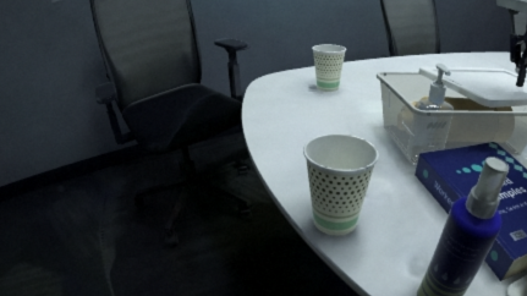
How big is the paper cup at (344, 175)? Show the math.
True size ≈ 12.8 cm
Edge pixels: (338, 133), (352, 229)
Apparent size = √((352 - 338)² + (229 - 133)²) = 97 px
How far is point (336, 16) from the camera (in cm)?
199.6
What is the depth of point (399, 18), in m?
1.540
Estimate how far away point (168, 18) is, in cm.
136.1
